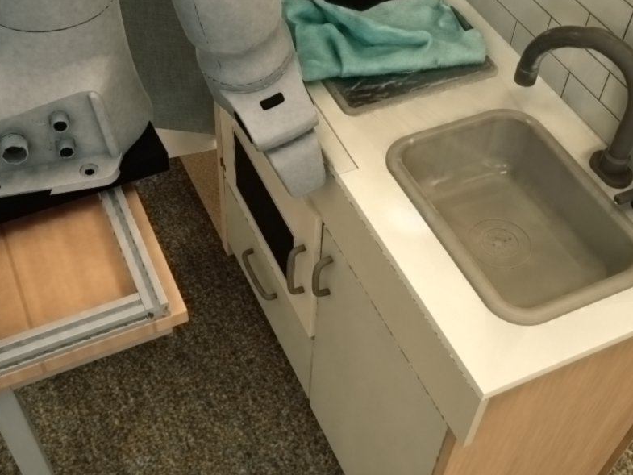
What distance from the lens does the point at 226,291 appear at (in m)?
1.344

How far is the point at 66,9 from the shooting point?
2.091 feet

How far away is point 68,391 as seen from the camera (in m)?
1.218

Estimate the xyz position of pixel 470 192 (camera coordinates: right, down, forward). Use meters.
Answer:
(0.159, -0.047, 0.865)

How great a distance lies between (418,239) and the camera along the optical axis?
0.752m

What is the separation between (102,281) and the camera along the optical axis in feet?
2.356

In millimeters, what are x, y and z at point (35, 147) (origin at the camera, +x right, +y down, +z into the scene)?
(-240, -77, 712)

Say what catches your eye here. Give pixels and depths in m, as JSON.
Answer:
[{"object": "faucet", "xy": [615, 46], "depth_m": 0.723}]

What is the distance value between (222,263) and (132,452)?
34.8cm

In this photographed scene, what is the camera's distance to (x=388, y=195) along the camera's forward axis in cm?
78.4

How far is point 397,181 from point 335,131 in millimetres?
90

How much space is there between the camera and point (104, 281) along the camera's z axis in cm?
71.8

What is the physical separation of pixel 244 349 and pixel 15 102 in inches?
26.62

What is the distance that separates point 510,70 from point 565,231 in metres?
0.198

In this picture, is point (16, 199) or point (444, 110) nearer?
point (16, 199)

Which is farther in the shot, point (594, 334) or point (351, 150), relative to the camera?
point (351, 150)

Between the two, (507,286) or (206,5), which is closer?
(206,5)

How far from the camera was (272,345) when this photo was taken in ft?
4.211
